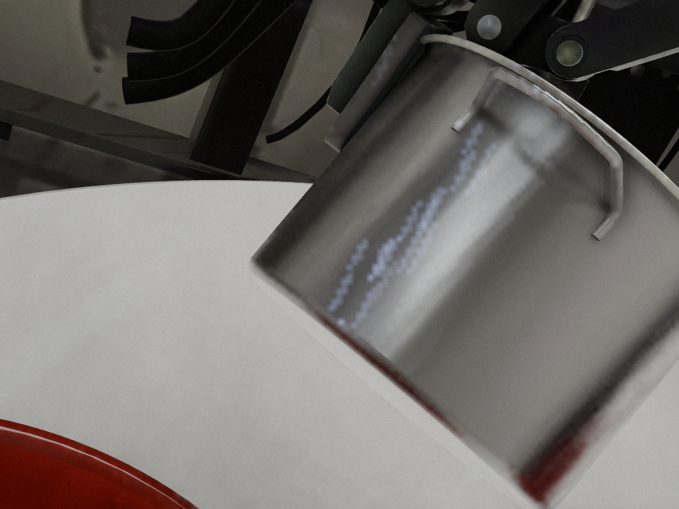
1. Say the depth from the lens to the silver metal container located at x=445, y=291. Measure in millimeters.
about 272 mm
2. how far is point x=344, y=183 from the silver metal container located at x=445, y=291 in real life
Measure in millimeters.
about 37 mm
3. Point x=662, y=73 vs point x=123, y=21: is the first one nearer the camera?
yes
